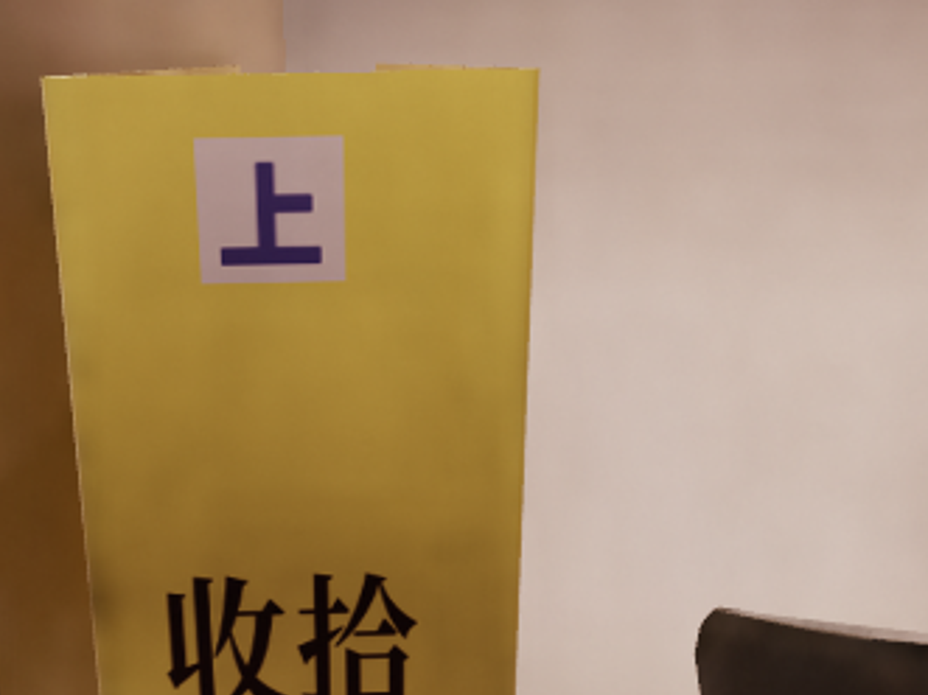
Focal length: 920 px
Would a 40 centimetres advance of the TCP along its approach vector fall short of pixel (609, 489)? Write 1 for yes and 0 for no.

0

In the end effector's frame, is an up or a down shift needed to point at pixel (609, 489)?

Down.

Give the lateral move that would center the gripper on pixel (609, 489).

10.5 centimetres right.

